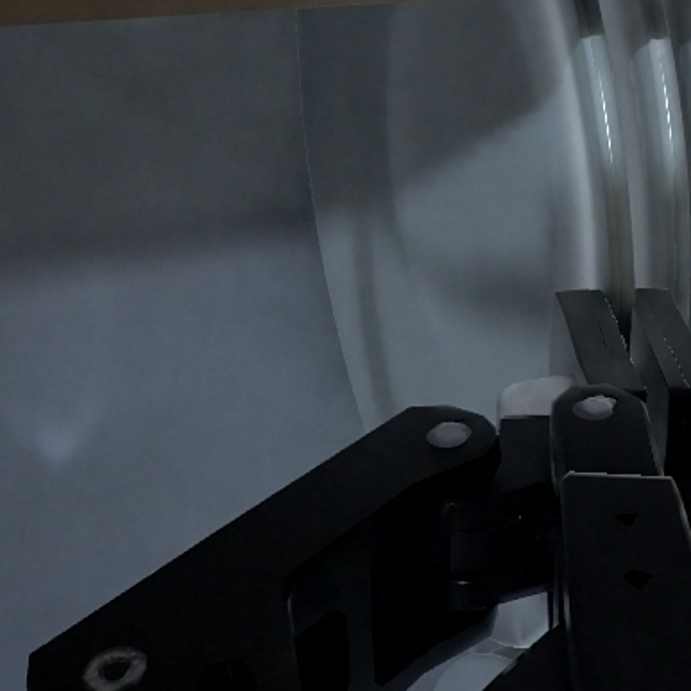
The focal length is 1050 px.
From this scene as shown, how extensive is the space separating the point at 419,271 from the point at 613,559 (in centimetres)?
22.0

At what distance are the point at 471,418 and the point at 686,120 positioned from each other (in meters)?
0.080

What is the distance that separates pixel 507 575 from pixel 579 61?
80mm

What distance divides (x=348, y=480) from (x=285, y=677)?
0.029 meters

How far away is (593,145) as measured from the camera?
0.158m

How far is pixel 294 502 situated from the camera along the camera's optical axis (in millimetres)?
112

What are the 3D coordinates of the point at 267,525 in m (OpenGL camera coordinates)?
(-0.008, -0.018, -0.109)

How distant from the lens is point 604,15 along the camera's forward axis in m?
0.188

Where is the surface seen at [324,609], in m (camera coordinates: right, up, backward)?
(-0.002, -0.026, -0.107)

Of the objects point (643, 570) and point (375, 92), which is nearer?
point (643, 570)

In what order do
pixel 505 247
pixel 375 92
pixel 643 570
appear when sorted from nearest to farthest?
pixel 643 570, pixel 505 247, pixel 375 92

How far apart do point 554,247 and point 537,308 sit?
19 millimetres

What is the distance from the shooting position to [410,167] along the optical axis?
30.0 cm

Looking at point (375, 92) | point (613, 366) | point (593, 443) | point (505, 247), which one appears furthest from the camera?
point (375, 92)

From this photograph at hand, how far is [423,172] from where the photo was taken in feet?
0.949

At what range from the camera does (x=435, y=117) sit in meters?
0.270

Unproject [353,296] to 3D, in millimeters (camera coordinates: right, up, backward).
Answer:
(3, 17, -355)

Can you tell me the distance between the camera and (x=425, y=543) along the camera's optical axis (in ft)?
0.432

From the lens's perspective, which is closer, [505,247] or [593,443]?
[593,443]

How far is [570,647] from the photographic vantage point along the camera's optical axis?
3.44 inches

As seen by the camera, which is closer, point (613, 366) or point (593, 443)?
point (593, 443)

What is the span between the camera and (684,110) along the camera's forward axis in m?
0.174

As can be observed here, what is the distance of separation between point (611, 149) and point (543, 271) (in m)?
0.068
